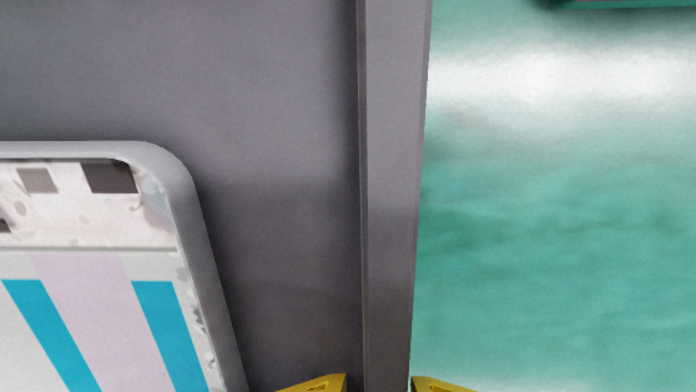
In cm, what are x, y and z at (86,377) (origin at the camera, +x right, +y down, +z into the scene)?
(-6.7, 4.6, 8.7)

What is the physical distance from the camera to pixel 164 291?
0.228ft

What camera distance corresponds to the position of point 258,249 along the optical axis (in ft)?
0.224

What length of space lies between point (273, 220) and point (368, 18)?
0.148 ft

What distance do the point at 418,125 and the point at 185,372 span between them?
0.086m

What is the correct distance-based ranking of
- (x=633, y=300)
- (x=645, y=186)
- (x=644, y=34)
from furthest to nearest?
(x=633, y=300), (x=645, y=186), (x=644, y=34)

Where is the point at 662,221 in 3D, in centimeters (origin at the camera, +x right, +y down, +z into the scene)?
(14.3, 1.1, 11.1)

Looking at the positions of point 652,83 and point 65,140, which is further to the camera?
point 652,83

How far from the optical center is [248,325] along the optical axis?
80 millimetres

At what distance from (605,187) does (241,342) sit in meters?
0.148

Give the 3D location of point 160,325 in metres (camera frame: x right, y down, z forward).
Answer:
(-0.043, 0.029, 0.075)

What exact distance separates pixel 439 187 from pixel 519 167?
0.035 m

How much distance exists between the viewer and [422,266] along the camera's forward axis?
140 millimetres

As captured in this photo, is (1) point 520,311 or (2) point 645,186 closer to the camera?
(2) point 645,186

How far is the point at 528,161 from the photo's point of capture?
0.108m

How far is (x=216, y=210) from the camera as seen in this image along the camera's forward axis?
65 millimetres

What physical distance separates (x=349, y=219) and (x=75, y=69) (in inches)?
2.29

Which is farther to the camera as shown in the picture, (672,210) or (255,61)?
(672,210)

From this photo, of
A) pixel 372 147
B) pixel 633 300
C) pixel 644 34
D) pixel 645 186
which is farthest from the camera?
pixel 633 300

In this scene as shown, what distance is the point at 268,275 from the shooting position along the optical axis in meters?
0.072

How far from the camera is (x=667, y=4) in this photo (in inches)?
2.77

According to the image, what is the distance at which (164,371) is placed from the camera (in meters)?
0.083

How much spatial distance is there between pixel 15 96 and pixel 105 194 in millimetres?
25
